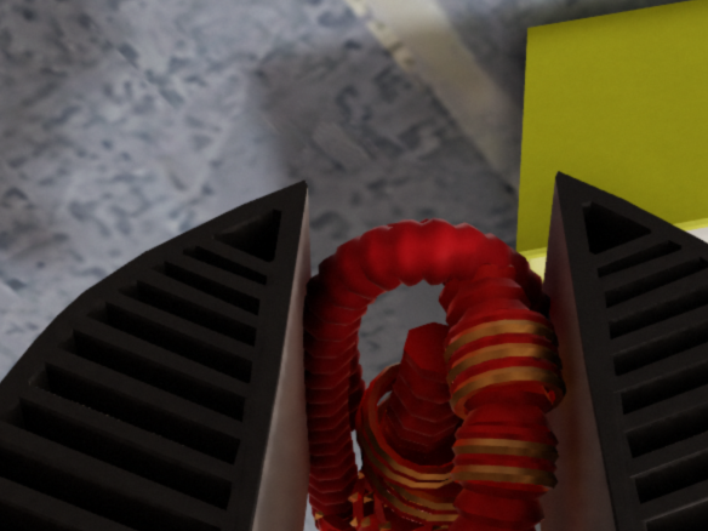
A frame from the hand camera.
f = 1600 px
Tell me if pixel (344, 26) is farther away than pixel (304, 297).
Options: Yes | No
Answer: Yes
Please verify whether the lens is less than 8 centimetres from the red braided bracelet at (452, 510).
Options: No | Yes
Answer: No
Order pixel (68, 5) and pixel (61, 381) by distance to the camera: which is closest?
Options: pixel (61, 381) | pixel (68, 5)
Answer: pixel (61, 381)
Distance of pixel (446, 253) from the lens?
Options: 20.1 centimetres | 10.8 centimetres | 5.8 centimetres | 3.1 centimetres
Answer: 10.8 centimetres
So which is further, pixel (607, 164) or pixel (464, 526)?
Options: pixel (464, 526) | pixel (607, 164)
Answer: pixel (607, 164)
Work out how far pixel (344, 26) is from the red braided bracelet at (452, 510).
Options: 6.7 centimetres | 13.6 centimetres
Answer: 6.7 centimetres
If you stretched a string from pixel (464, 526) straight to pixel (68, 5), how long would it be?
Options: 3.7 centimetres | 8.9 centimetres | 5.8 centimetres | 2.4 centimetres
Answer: 8.9 centimetres
